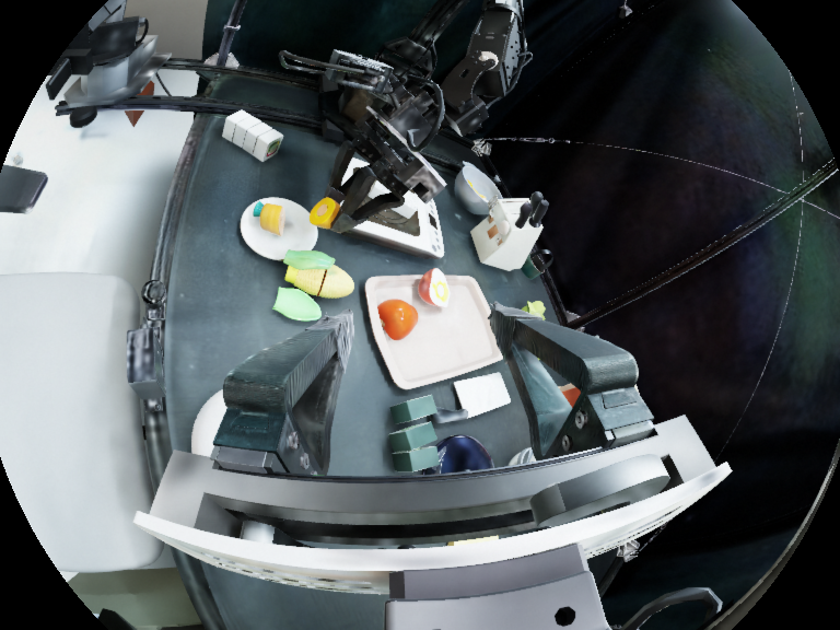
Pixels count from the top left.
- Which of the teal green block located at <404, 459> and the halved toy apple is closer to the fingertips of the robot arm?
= teal green block
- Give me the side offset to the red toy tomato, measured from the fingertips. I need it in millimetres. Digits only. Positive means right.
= -8
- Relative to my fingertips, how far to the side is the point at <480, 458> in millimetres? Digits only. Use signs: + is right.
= 81
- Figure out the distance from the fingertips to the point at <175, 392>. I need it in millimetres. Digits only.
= 242
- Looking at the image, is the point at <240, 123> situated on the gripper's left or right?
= left
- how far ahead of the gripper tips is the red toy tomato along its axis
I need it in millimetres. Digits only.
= 172
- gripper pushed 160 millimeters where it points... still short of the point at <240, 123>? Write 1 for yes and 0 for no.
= 1
